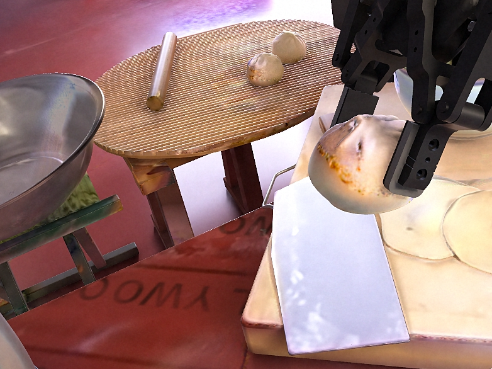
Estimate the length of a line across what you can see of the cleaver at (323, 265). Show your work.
True size ~ 9.3 cm
Edges: (274, 274), (386, 254)
Apparent size = sqrt((386 - 274)**2 + (274 - 254)**2) = 114 px
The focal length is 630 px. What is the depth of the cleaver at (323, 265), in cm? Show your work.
Distance = focal length * true size / apparent size = 630 * 9.3 / 114 = 51.4 cm
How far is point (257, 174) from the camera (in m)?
1.218
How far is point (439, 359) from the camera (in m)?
0.448
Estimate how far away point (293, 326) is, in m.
0.465
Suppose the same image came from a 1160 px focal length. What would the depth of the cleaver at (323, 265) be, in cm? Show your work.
Distance = focal length * true size / apparent size = 1160 * 9.3 / 114 = 94.6 cm
